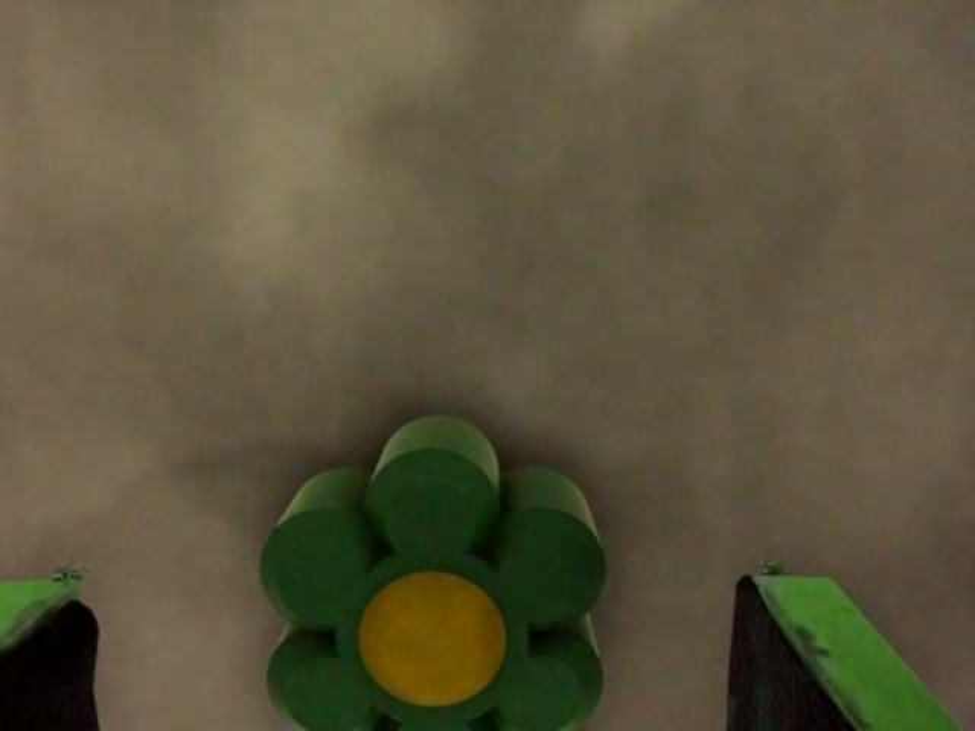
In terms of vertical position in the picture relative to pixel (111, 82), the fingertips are further down.
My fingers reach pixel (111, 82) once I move 42 mm to the left, 58 mm up and 36 mm forward.
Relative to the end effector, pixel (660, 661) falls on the right.
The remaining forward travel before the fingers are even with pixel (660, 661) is 35 mm.
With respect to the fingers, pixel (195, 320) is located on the left.
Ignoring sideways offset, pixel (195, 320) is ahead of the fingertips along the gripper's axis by 36 mm.
